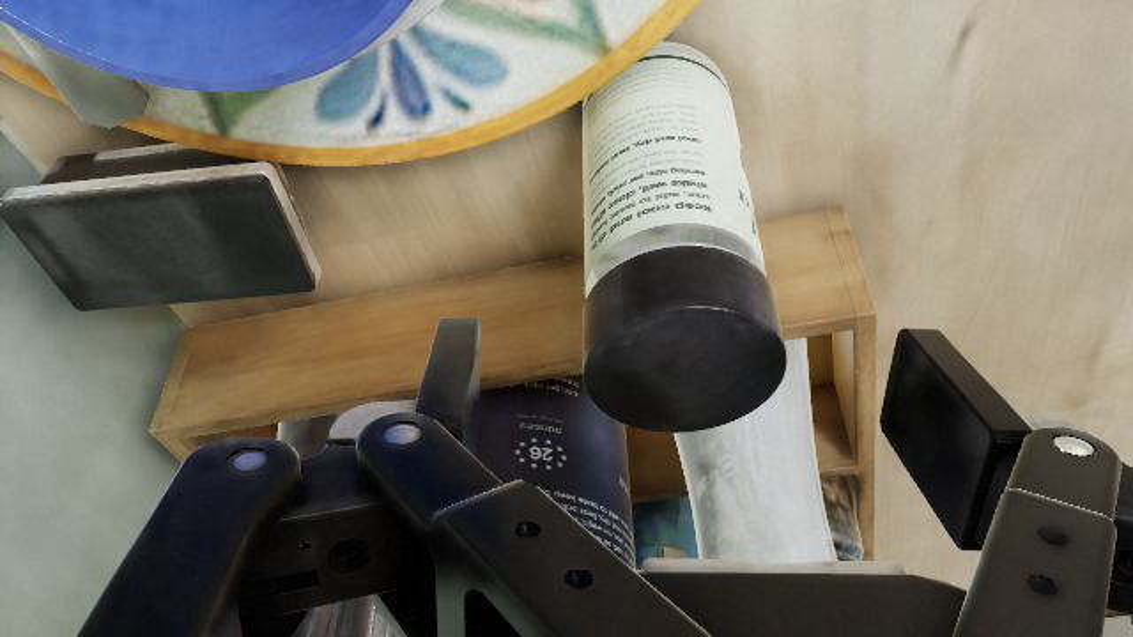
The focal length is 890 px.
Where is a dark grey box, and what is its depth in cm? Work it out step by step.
Location: (87, 237)
Endpoints: (16, 236), (300, 213)
Apparent size = √((300 - 16)² + (236 - 213)²) = 285 px
Real size ≈ 9.1 cm
Distance = focal length × real size / apparent size = 890 × 9.1 / 285 = 28.4 cm
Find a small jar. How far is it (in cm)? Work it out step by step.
Location: (680, 140)
Endpoints: (582, 174), (742, 155)
Apparent size = √((742 - 582)² + (174 - 155)²) = 161 px
Real size ≈ 4.4 cm
Distance = focal length × real size / apparent size = 890 × 4.4 / 161 = 24.3 cm
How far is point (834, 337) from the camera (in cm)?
35.1
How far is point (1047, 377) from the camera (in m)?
0.400
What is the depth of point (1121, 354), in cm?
38.8
